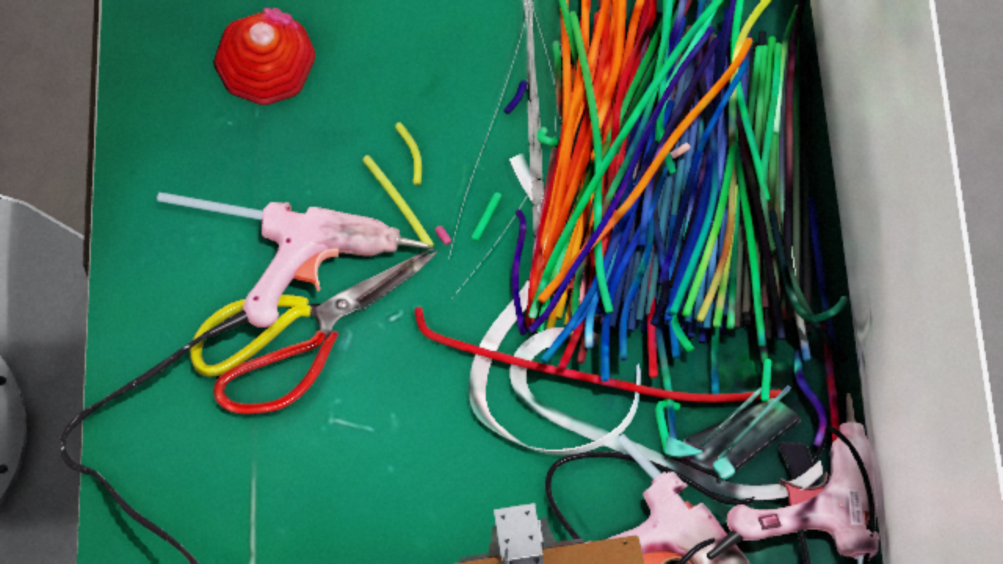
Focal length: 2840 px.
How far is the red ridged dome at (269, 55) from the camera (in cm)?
228.9
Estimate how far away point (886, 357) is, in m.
2.032
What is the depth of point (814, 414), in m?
2.135
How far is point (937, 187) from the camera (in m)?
1.821
